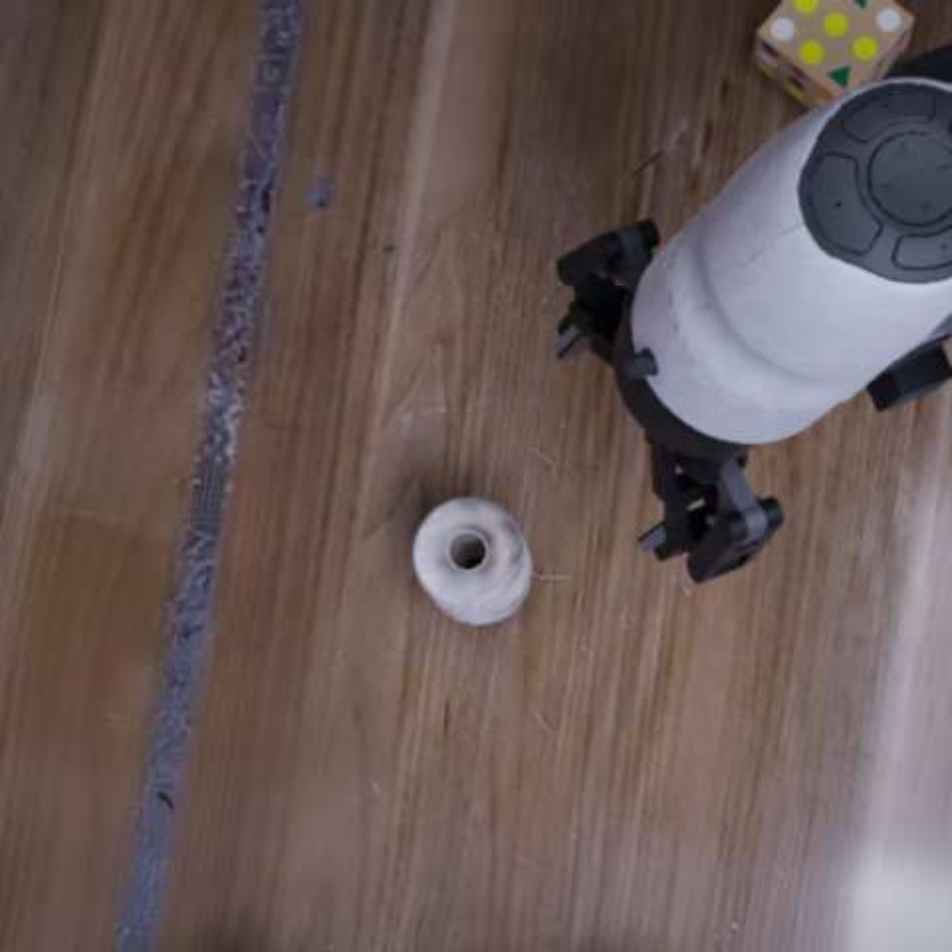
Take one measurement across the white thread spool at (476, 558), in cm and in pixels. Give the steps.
Real span ≈ 5.2 cm
Edge pixels: (426, 592), (519, 530)
Span in pixels = √((519 - 426)² + (592 - 530)²) = 112 px
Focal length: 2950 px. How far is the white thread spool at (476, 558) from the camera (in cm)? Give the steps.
Depth = focal length · real span / span in pixels = 2950 · 5.2 / 112 = 137.0 cm
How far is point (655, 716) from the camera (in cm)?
146.9
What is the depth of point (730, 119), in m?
1.511
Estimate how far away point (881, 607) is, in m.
1.476
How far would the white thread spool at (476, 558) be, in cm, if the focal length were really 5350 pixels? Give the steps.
Depth = focal length · real span / span in pixels = 5350 · 5.2 / 112 = 248.4 cm
